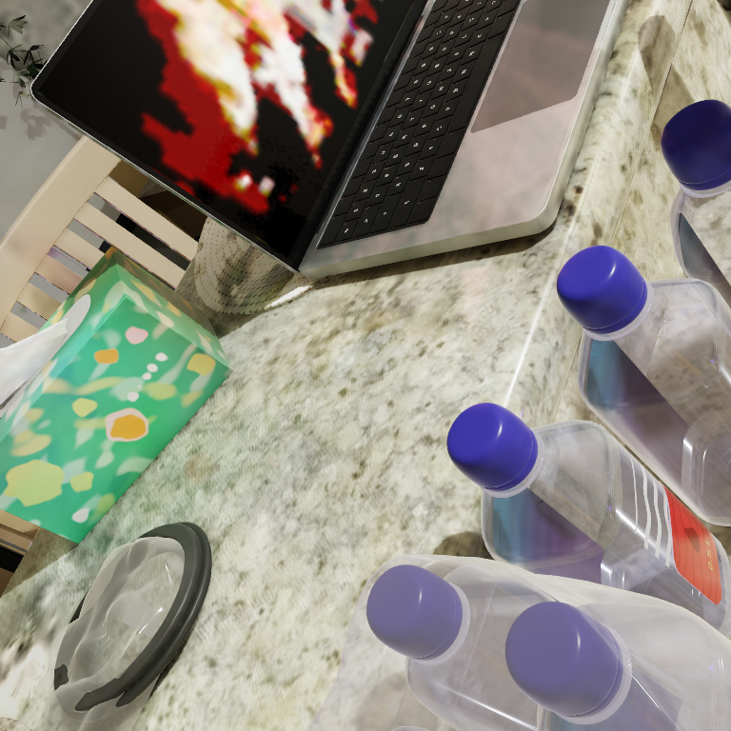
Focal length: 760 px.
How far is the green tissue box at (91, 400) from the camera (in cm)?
57.1
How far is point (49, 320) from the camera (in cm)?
62.6
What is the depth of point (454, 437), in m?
0.295
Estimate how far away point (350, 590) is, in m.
0.378
